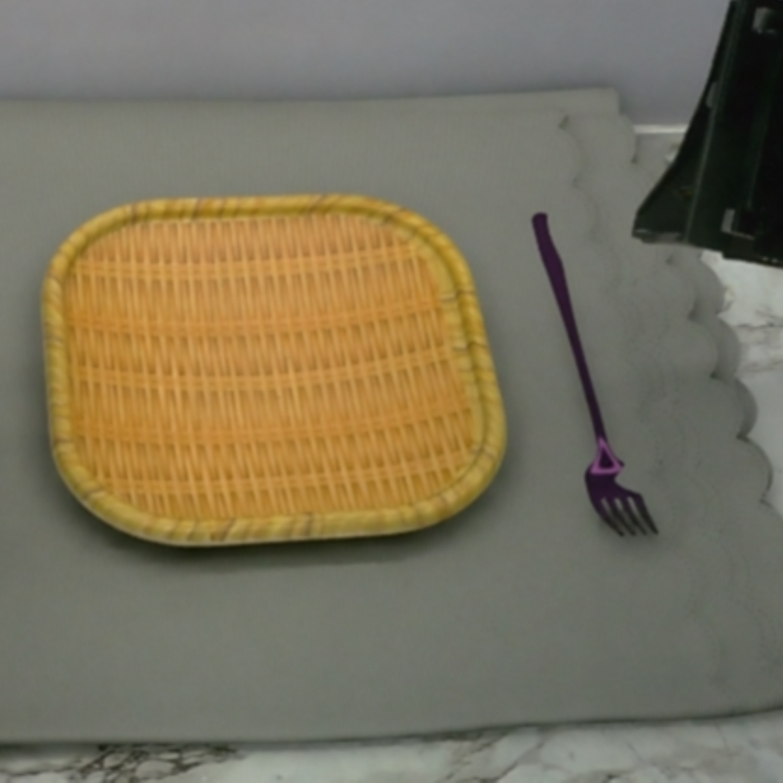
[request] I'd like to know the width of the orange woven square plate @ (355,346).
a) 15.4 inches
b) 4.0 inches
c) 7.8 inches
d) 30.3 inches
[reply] c) 7.8 inches
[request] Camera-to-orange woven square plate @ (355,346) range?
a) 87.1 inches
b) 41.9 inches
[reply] b) 41.9 inches
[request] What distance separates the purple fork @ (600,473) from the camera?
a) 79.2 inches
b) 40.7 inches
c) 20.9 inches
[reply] b) 40.7 inches
